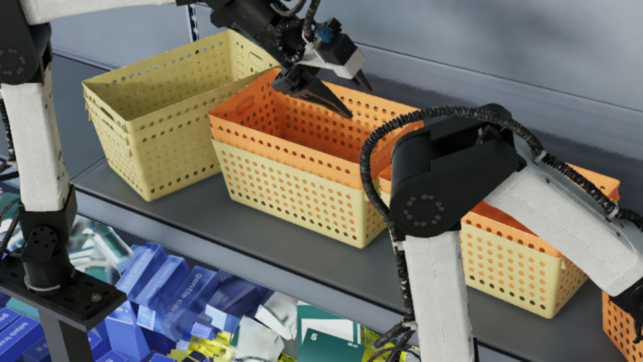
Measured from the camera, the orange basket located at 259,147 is 1.57 m away.
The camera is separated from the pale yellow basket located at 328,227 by 1.62 m.
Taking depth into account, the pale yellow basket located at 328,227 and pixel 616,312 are 0.46 m apart.
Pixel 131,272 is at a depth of 2.03 m.
